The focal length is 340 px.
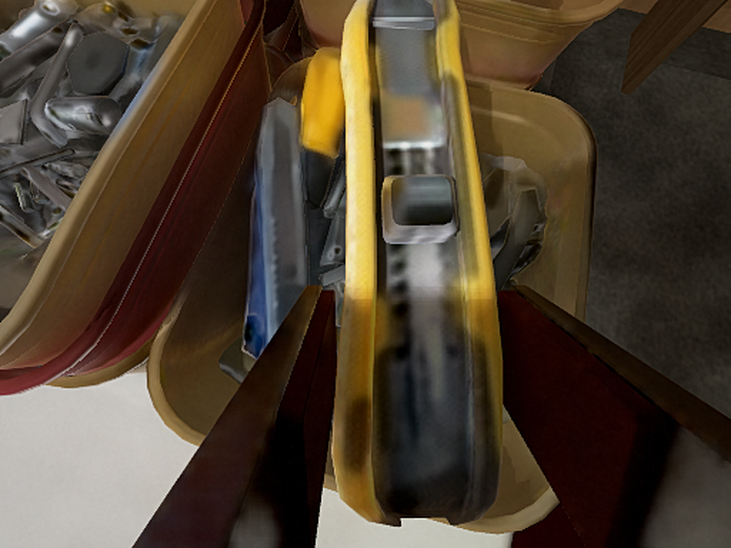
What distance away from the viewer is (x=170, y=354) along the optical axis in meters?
0.140

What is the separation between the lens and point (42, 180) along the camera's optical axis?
0.483 feet

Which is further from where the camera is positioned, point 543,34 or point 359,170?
point 543,34

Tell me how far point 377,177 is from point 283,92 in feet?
0.412

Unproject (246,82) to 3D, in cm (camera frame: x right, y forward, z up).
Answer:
(-5.5, 15.9, 8.9)

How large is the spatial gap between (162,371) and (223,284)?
45 millimetres

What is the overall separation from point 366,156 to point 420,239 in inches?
0.93

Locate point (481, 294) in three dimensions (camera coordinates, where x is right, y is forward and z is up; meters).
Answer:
(0.025, 0.073, -0.004)

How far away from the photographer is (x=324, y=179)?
0.178 metres

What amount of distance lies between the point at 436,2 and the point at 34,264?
176 millimetres

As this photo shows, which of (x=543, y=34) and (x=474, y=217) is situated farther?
(x=543, y=34)

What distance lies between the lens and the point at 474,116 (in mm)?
191

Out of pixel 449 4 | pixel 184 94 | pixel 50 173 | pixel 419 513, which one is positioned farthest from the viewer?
pixel 50 173

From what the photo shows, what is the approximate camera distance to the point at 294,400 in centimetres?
4.0

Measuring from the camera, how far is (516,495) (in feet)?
0.420

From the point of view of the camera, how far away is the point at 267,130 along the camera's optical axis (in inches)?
6.43

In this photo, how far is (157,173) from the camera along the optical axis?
12.7cm
